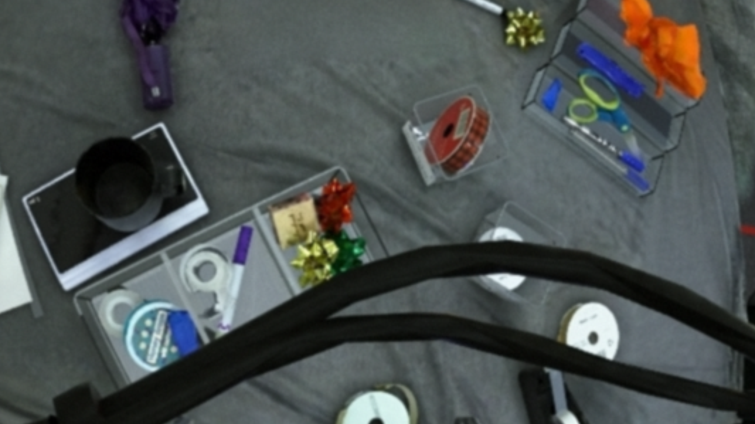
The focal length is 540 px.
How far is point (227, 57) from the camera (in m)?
0.666
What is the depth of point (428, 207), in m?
0.691
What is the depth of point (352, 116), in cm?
68.8
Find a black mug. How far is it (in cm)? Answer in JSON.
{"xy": [128, 194], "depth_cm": 56.1}
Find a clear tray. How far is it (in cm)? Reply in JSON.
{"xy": [650, 118], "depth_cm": 76.2}
